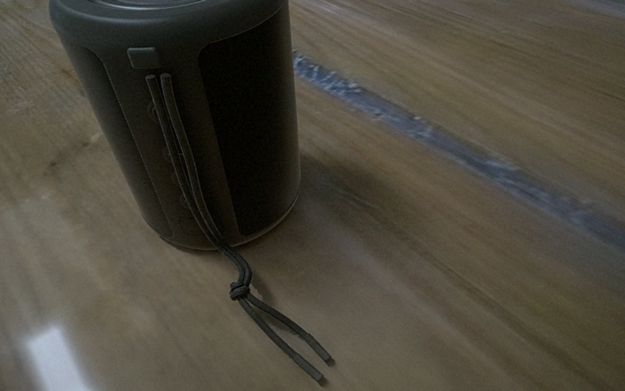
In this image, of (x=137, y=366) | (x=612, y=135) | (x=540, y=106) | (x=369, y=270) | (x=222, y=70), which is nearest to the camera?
(x=222, y=70)

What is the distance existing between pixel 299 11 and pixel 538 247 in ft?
0.905

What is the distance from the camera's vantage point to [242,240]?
18.6cm

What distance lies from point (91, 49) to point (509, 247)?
0.175 m

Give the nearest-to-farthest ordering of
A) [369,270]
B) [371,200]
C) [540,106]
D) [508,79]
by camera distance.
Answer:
[369,270]
[371,200]
[540,106]
[508,79]

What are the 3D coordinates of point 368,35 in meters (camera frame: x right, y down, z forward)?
(0.043, -0.123, 0.330)

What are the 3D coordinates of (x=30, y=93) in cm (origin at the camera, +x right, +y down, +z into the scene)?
(-18.9, -6.9, 28.6)

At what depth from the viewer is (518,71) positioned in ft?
0.942

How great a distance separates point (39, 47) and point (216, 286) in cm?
27.9

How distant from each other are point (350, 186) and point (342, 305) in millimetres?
68

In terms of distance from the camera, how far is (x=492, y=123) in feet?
0.813

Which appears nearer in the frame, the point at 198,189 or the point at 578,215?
the point at 198,189

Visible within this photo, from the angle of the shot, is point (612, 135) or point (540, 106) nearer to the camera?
point (612, 135)

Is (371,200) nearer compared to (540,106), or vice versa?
(371,200)

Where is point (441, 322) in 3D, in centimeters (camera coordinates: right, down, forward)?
(4.9, 4.8, 16.3)

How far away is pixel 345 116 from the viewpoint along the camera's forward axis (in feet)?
0.842

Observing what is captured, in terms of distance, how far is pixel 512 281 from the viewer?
17.4 centimetres

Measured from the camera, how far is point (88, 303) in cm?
17.3

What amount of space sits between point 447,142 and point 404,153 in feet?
0.087

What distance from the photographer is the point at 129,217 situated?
0.673 feet

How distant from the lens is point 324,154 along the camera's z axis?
233 millimetres

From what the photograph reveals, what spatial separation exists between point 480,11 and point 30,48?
0.362 metres

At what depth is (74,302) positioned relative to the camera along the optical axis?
0.569 feet
